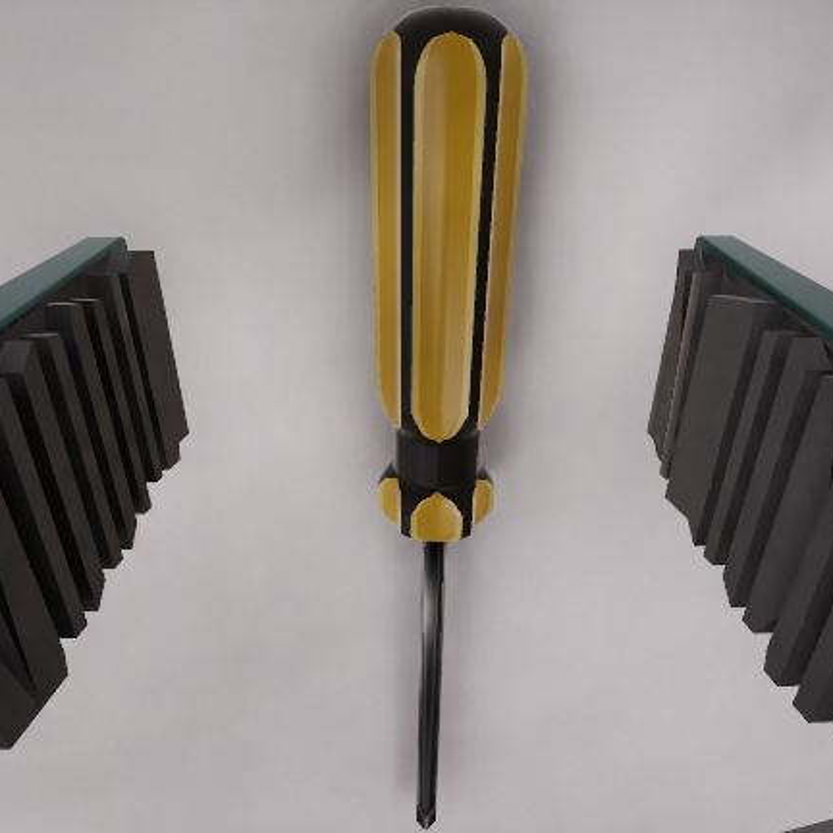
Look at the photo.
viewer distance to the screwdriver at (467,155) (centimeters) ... 8
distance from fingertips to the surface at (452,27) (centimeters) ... 4
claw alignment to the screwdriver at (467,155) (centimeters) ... right: 1, then up: 2
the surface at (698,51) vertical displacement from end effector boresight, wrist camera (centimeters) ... up: 3
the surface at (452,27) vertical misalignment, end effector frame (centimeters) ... up: 3
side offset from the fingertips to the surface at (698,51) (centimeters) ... right: 4
